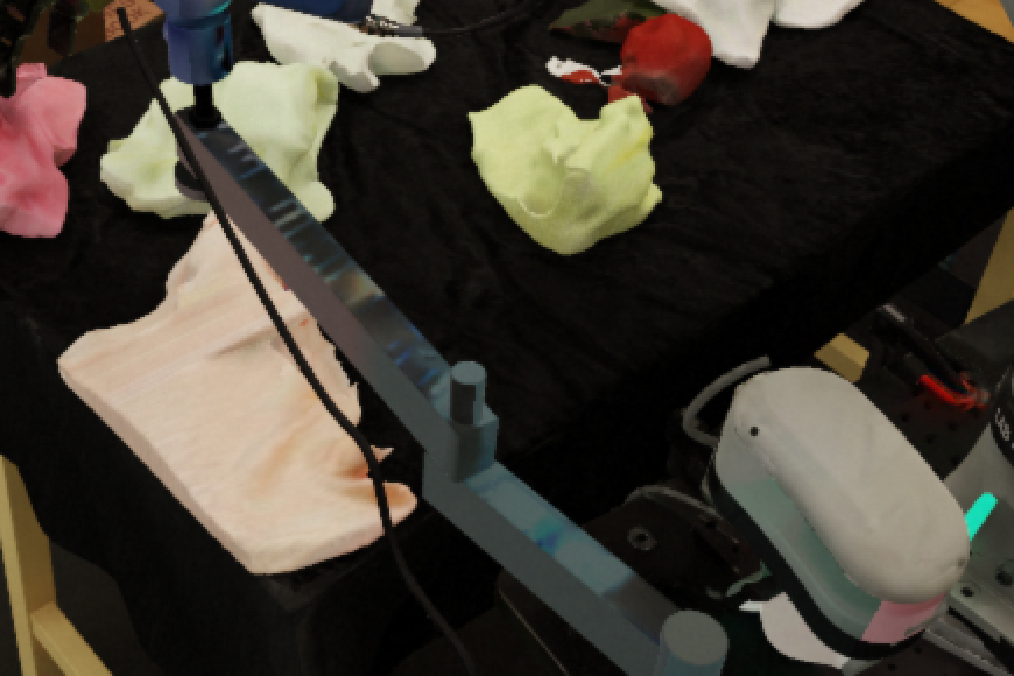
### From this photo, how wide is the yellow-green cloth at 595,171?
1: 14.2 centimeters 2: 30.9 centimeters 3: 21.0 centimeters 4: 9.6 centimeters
1

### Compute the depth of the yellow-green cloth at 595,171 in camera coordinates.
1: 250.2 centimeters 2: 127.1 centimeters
2

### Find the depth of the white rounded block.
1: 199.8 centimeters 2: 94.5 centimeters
2

